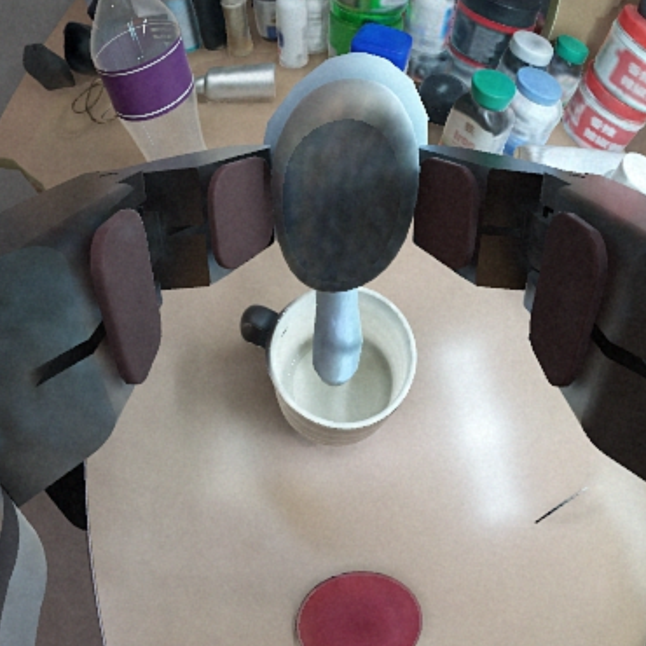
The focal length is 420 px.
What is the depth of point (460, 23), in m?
0.43
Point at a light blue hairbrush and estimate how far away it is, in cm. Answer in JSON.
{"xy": [315, 184], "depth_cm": 12.2}
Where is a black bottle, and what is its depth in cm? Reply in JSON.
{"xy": [210, 9], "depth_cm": 44.4}
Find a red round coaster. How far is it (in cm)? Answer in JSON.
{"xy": [337, 627], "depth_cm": 24.8}
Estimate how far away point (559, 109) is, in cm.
37.6
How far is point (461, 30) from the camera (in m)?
0.43
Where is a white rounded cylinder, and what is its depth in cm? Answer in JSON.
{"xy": [297, 13], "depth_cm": 41.6}
